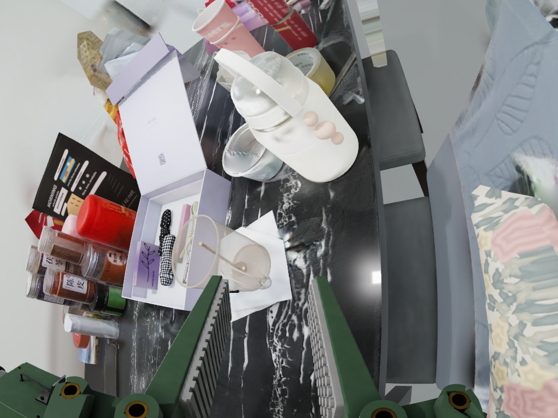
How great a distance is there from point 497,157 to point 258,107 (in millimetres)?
290

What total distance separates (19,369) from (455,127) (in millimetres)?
723

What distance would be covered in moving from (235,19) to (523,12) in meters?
0.443

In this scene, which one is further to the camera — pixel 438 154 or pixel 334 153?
pixel 438 154

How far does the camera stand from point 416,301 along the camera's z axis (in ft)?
1.647

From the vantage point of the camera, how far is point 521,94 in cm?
20.4

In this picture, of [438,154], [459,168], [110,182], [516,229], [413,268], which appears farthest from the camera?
[110,182]

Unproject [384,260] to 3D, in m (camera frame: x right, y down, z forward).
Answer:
(0.120, 0.059, 0.306)

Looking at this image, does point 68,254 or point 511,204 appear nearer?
point 511,204

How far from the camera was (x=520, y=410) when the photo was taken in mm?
111

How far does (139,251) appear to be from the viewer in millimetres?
505

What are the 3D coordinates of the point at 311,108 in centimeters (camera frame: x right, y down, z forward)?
(3.2, -10.0, 27.1)

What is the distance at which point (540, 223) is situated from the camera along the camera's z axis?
140 mm

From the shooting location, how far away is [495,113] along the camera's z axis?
0.266 meters

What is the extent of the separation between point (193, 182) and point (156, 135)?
4.68 inches

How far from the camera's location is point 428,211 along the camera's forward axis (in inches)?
21.58

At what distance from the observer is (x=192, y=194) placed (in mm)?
532
